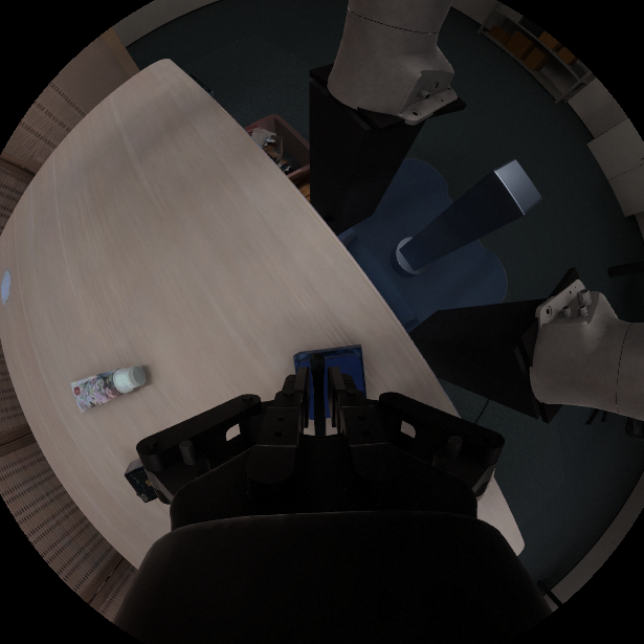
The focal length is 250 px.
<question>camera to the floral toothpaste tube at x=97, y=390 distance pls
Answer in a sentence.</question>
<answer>Measured from the camera, the floral toothpaste tube at x=97, y=390 is 227 mm away.</answer>
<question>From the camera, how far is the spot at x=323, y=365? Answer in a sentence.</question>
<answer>The spot at x=323, y=365 appears at a camera distance of 153 mm.</answer>
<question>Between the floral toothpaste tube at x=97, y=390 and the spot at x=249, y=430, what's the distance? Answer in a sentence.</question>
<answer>The distance from the floral toothpaste tube at x=97, y=390 to the spot at x=249, y=430 is 289 mm.</answer>
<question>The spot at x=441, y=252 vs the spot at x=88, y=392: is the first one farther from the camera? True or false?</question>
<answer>true</answer>
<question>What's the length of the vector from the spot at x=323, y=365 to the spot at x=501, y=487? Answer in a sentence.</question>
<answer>The segment joining the spot at x=323, y=365 and the spot at x=501, y=487 has a length of 1640 mm.</answer>
